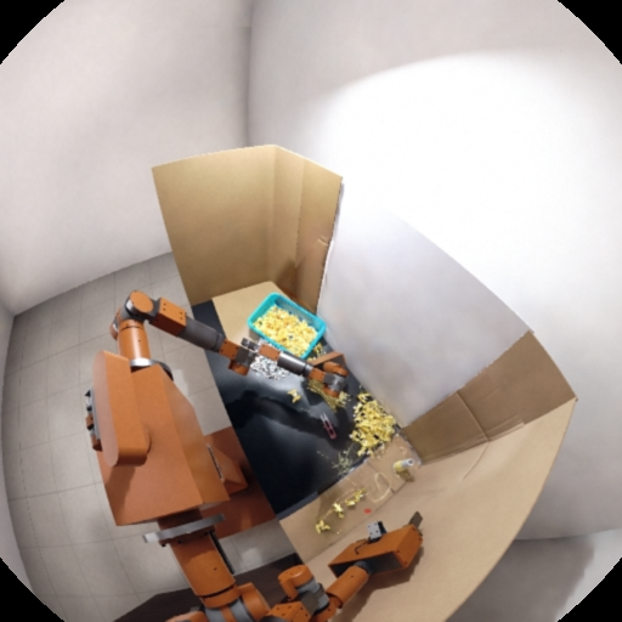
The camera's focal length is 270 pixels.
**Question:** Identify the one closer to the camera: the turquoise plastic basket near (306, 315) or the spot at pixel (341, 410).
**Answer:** the spot at pixel (341, 410)

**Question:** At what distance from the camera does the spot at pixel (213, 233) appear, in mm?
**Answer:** 1023 millimeters

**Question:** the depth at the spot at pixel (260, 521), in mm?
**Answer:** 1068 millimeters

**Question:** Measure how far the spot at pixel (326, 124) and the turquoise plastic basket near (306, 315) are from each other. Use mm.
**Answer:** 922 millimeters

